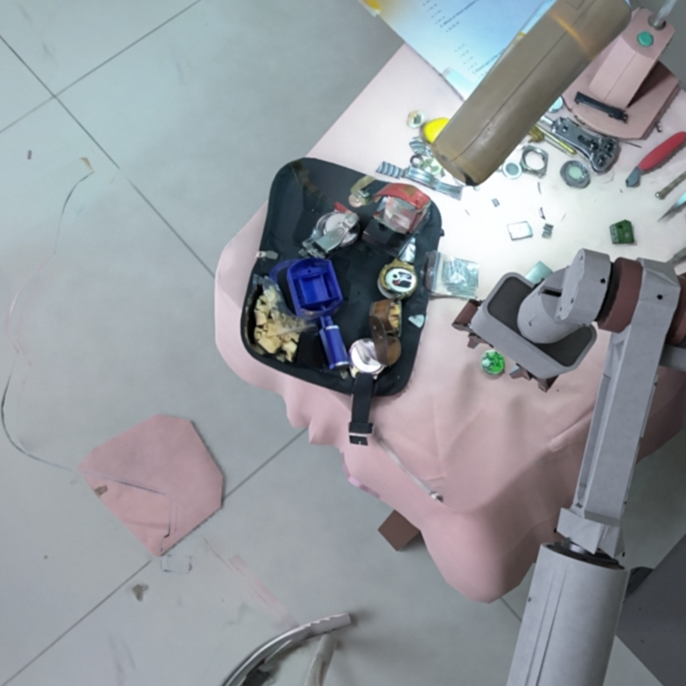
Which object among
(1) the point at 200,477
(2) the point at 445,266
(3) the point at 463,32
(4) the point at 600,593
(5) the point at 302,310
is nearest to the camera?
(4) the point at 600,593

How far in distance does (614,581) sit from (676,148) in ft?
2.099

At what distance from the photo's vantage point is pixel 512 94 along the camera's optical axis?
0.708 meters

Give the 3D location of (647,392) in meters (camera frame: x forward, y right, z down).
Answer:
(0.489, 0.180, 0.029)

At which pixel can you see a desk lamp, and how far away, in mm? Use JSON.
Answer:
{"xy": [573, 26], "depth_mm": 716}

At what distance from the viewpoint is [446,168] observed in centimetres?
71.7

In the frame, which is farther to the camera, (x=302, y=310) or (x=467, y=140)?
(x=302, y=310)

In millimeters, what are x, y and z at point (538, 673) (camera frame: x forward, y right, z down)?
(478, 113, 191)

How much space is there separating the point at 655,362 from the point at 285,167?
49.5 centimetres

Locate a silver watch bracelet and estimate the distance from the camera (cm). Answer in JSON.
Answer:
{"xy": [421, 176], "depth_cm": 90.7}

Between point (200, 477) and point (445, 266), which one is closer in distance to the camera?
point (445, 266)

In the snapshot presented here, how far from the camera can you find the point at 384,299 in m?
0.832

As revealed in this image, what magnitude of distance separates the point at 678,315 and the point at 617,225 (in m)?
0.453

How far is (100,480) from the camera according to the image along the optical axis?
3.629ft

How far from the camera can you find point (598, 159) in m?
0.936

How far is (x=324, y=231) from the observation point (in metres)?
0.869

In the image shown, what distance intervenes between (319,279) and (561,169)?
31.1cm

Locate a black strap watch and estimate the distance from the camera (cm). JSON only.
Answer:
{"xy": [362, 351], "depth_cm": 82.6}

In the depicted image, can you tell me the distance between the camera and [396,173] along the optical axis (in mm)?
908

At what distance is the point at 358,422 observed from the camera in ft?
2.648
